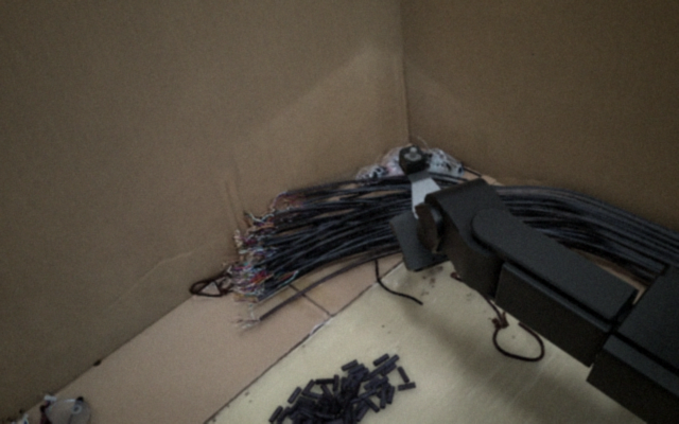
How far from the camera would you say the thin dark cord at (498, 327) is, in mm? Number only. 731
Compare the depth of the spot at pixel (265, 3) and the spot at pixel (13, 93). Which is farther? spot at pixel (265, 3)
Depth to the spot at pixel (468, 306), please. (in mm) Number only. 766
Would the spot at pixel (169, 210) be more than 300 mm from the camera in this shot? Yes.
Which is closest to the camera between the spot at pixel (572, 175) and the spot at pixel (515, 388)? spot at pixel (515, 388)
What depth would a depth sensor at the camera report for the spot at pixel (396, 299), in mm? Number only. 791
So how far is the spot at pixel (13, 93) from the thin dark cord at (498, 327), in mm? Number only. 581
